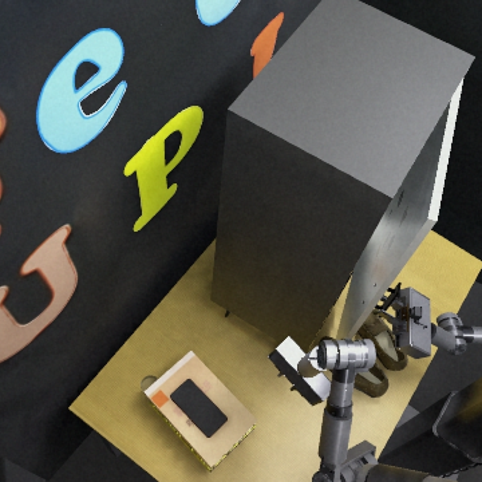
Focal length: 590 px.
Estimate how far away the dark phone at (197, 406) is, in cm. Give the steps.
Actual size: about 15.5 cm
Endpoints: (178, 386), (219, 429)
Apparent size = sqrt((219 - 178)^2 + (429 - 386)^2) = 59 px
Depth = focal length * actual size / apparent size = 590 * 15.5 / 59 = 155.0 cm
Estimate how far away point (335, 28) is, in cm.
113.6
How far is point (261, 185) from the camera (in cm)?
112.8
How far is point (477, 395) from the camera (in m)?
1.539
